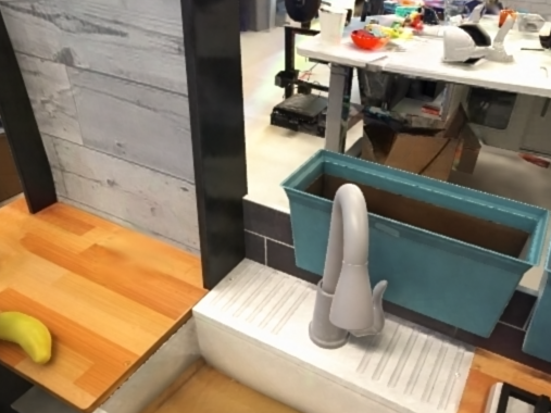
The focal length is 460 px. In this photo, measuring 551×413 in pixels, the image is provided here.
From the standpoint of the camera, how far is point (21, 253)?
662 mm

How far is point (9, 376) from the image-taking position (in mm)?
779

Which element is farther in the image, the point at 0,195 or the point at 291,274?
the point at 0,195

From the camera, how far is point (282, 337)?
0.53m

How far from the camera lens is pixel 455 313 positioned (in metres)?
0.46

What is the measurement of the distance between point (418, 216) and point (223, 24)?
0.948ft

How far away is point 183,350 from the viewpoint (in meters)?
0.57

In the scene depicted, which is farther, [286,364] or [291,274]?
[291,274]

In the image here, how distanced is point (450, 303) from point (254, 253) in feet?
0.91

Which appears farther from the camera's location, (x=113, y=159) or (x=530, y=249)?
(x=113, y=159)

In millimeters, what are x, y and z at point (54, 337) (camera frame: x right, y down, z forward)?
(-249, 150, 533)

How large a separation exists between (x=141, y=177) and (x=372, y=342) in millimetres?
372

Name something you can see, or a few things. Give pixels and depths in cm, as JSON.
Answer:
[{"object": "yellow banana", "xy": [40, 343], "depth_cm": 49.7}, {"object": "gray faucet", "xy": [350, 284], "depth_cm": 36.1}]

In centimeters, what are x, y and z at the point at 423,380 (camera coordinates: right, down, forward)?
(15.9, 18.8, 47.3)

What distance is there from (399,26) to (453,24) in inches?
7.90

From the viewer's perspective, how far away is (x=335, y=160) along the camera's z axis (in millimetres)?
554

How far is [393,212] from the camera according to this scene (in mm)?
531

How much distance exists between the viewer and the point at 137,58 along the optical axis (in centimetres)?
54.6
